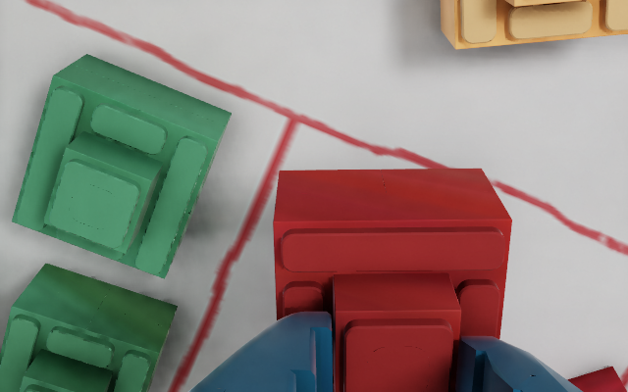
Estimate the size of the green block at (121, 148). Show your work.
True size ~ 3.6 cm
Edge pixels: (83, 248), (148, 79)
Apparent size = sqrt((148 - 83)**2 + (248 - 79)**2) = 181 px
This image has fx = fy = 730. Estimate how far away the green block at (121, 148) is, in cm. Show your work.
Distance = focal length * true size / apparent size = 730 * 3.6 / 181 = 14.5 cm
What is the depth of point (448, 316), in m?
0.092
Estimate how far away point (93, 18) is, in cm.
14.7
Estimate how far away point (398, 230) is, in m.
0.097
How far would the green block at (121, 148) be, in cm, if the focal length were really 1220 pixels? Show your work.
Distance = focal length * true size / apparent size = 1220 * 3.6 / 181 = 24.3 cm
